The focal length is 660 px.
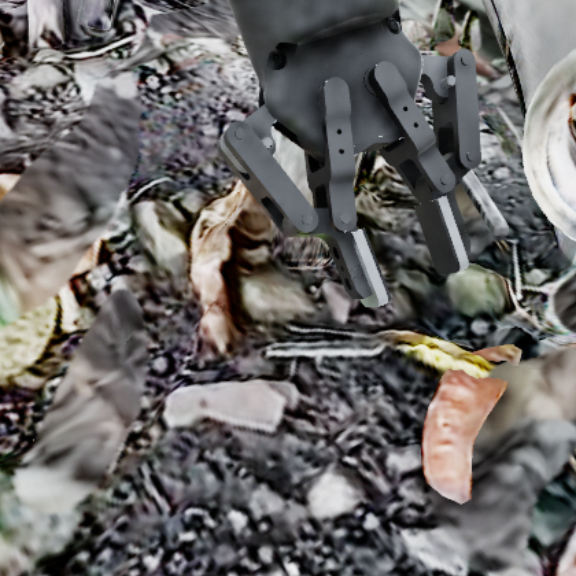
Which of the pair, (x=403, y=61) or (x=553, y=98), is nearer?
(x=553, y=98)

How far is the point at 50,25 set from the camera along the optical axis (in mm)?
533

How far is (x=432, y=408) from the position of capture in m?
0.342

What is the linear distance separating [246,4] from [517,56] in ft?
0.747

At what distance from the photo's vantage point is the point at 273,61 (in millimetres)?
298

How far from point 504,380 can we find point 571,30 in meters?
0.221

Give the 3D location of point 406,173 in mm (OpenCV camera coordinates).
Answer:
(60, -58, 335)

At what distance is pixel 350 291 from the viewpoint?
1.045 feet

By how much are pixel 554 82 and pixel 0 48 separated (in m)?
0.432

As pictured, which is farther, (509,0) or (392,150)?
(509,0)

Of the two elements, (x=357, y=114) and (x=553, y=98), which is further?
(x=357, y=114)

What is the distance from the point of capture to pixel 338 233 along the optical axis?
1.012 ft

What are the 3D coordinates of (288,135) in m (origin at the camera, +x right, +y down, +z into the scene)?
(0.000, -0.073, 0.315)

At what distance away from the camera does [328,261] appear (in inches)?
17.12

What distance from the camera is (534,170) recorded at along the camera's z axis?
286mm

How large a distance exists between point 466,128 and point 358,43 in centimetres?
6.7

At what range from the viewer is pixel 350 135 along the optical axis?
0.986 ft
